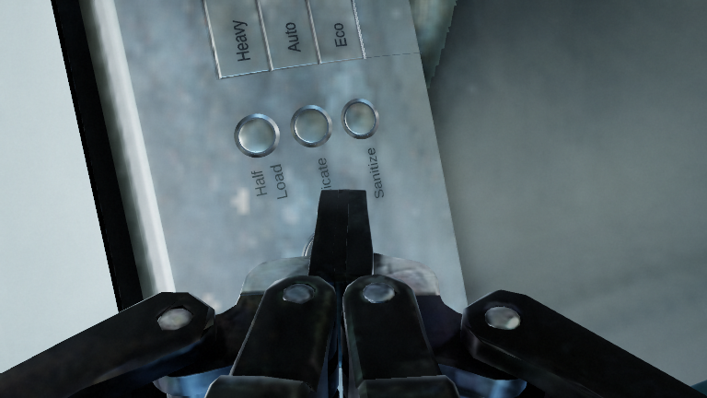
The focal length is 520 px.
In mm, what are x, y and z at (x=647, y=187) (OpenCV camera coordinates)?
(129, -5, 230)

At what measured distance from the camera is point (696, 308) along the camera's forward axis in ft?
0.79

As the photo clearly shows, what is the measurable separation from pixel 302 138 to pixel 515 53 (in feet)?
0.32

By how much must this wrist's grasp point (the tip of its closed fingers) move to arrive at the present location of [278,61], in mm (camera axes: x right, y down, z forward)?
(-20, -48, 27)

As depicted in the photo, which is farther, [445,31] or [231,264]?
[445,31]

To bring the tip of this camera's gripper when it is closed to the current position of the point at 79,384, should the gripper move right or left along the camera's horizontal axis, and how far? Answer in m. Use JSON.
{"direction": "left", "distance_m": 0.033}

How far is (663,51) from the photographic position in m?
0.24

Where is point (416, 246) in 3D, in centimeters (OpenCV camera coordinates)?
(2.0, 1.5, 16.8)

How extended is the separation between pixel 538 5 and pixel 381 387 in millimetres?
192

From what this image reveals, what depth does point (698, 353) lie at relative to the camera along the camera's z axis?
0.24m

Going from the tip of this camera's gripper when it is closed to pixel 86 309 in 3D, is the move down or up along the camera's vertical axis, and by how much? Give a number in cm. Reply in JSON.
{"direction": "down", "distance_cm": 2.4}

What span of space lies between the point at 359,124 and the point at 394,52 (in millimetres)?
28

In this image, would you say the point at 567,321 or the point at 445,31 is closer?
the point at 567,321

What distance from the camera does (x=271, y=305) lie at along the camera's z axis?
0.263 ft

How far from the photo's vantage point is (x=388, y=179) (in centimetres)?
16.5

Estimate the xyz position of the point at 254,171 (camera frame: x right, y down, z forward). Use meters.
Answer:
(-0.029, -0.008, 0.152)

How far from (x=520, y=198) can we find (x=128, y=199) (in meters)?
0.14

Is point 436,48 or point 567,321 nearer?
point 567,321

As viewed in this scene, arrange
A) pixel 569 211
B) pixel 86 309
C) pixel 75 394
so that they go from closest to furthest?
pixel 75 394
pixel 86 309
pixel 569 211

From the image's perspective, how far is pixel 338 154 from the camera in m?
0.16

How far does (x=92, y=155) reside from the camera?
20.5cm

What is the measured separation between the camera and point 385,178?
0.17 meters

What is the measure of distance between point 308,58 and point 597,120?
5.14 inches

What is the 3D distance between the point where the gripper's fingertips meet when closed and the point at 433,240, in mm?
51

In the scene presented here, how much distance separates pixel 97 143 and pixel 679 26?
270 millimetres

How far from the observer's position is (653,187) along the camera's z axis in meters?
0.23

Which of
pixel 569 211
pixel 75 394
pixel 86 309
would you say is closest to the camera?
pixel 75 394
